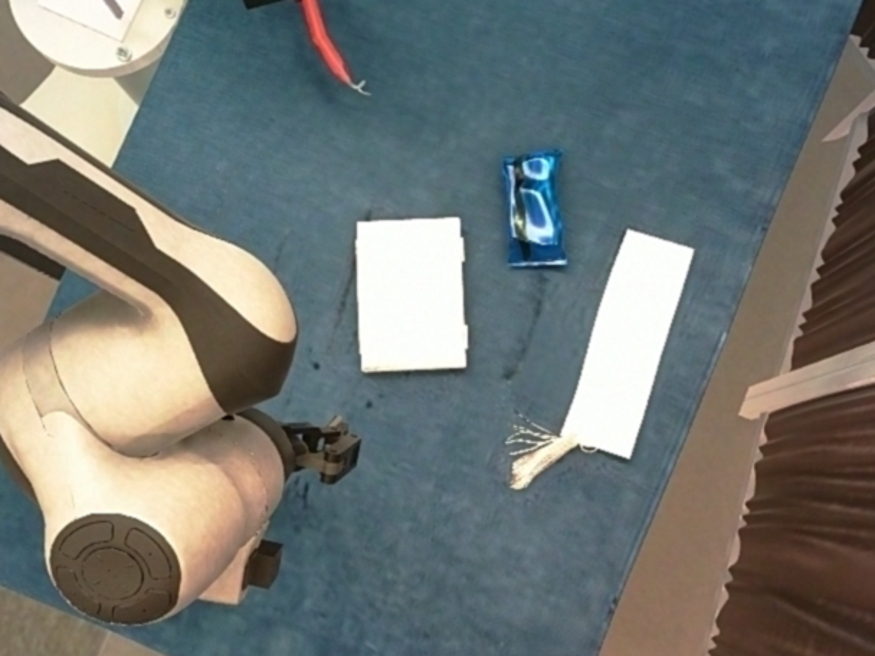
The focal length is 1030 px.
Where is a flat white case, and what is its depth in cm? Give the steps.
Pixel: (406, 320)
Endpoints: (408, 220), (414, 369)
Size in the image = √((414 − 408)² + (369 − 220)²) = 149 px
Real size ≈ 13.9 cm
Depth = focal length × real size ÷ size in the image = 1030 × 13.9 ÷ 149 = 96.1 cm
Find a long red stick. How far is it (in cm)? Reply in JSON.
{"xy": [314, 23], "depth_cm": 92.4}
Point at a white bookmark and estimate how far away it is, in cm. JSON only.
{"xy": [655, 278], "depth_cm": 95.7}
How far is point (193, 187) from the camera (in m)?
0.97
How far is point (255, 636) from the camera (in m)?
0.94
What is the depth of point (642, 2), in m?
0.98
